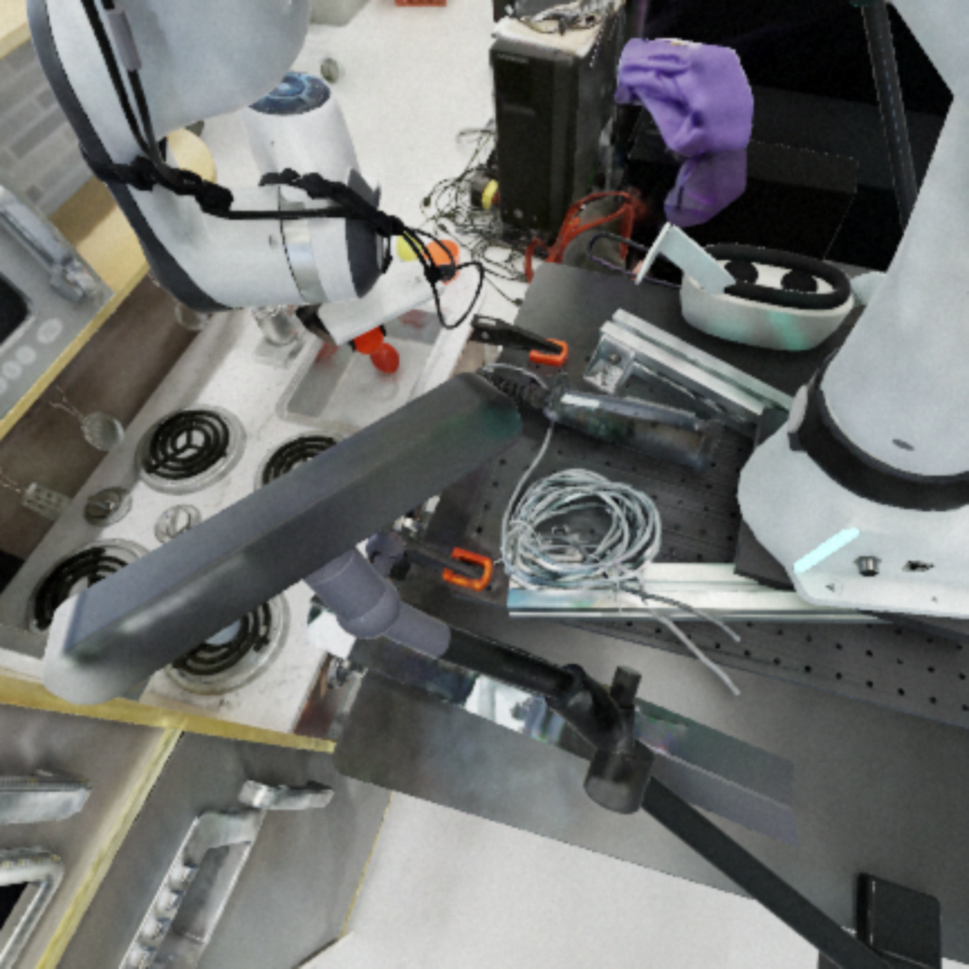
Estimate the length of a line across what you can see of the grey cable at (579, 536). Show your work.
Actual size: about 12.4 cm
Opposite edges: (513, 513), (652, 562)
Size in pixels = sqrt((652 - 513)^2 + (562 - 513)^2) = 147 px
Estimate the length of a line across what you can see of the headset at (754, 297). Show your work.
Actual size: about 10.1 cm
Opposite edges: (744, 343), (766, 249)
Size in pixels = sqrt((766 - 744)^2 + (343 - 249)^2) = 97 px
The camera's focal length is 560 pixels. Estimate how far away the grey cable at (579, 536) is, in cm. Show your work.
Distance from the camera = focal length * actual size / size in pixels = 560 * 12.4 / 147 = 47.2 cm
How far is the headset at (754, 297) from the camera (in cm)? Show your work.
Distance from the camera = focal length * actual size / size in pixels = 560 * 10.1 / 97 = 58.3 cm
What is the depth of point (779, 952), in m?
0.94
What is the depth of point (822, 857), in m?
0.41
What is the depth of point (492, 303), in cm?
164.7
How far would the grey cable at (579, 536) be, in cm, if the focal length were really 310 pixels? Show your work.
Distance from the camera = focal length * actual size / size in pixels = 310 * 12.4 / 147 = 26.1 cm
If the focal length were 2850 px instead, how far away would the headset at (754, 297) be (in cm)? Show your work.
Distance from the camera = focal length * actual size / size in pixels = 2850 * 10.1 / 97 = 296.8 cm
